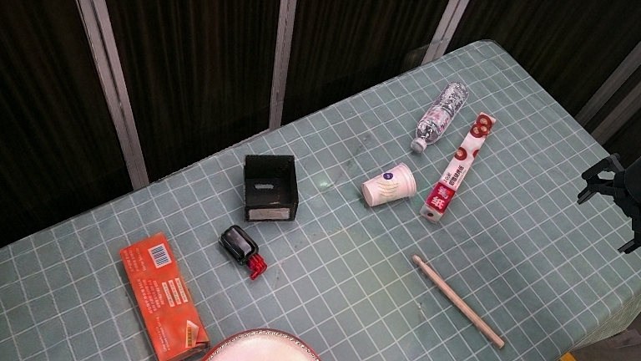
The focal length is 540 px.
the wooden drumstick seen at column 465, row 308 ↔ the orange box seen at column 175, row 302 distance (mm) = 548
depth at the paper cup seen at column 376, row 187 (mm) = 1112
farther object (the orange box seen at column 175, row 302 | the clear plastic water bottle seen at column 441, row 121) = clear plastic water bottle
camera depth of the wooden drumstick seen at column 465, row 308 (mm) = 1042
